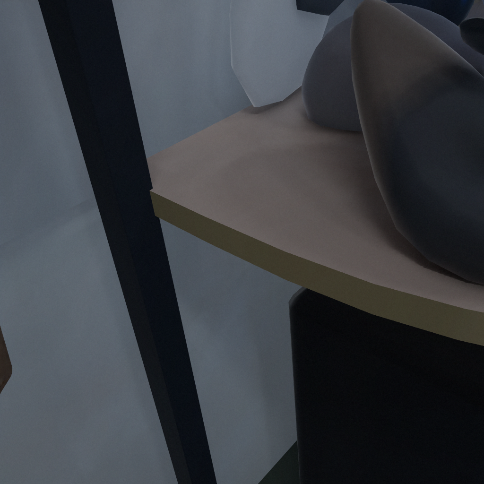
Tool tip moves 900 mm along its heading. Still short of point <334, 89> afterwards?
no
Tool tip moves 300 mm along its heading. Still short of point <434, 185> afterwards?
no
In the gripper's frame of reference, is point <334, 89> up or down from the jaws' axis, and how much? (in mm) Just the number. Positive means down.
38
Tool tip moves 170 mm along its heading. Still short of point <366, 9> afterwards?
yes
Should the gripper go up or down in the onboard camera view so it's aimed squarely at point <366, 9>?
up
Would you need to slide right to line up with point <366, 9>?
yes
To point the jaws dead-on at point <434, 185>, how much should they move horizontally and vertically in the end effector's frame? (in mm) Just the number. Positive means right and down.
103, 62
